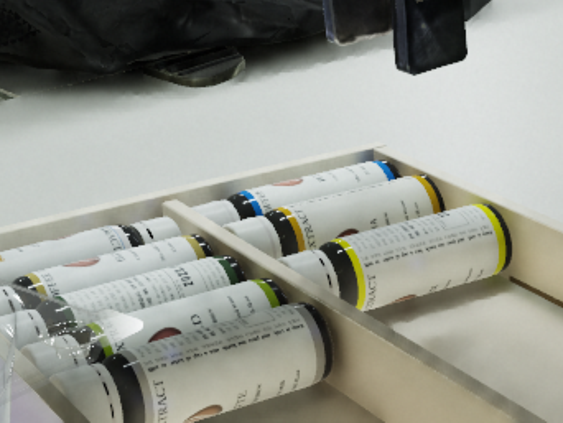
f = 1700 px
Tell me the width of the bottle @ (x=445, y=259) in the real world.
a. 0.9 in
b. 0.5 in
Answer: a
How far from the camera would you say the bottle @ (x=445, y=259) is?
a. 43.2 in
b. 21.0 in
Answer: b
